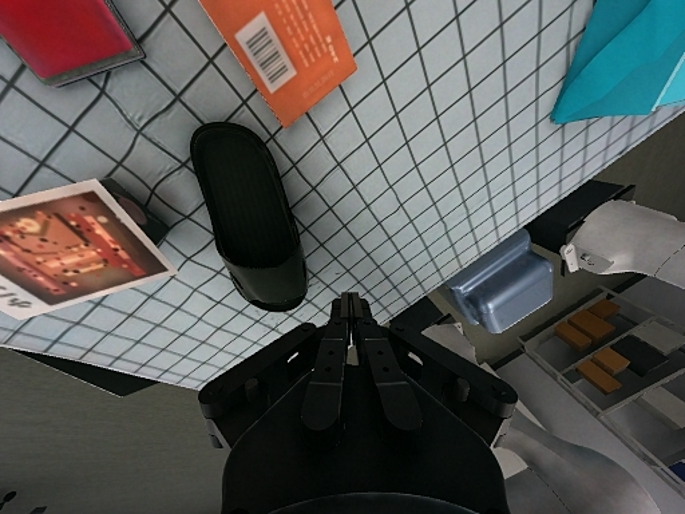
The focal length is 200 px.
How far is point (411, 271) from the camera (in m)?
0.42
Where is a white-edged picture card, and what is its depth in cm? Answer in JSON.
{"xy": [66, 257], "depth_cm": 16.5}
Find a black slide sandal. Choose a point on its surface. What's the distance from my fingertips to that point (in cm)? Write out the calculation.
Where the fingertips would meet: pixel (350, 308), depth: about 16.1 cm
Black slide sandal: pixel (248, 190), depth: about 24.3 cm
Forward = object depth - fingertip depth = 24.3 - 16.1 = 8.2 cm
Right of the fingertips: about -11.8 cm
Down from the fingertips: about -11.9 cm
Distance = sqrt(forward^2 + right^2 + down^2) = sqrt(8.2^2 + (-11.8)^2 + (-11.9)^2) = 18.7 cm
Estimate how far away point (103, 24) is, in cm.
15.5
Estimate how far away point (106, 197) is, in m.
0.15
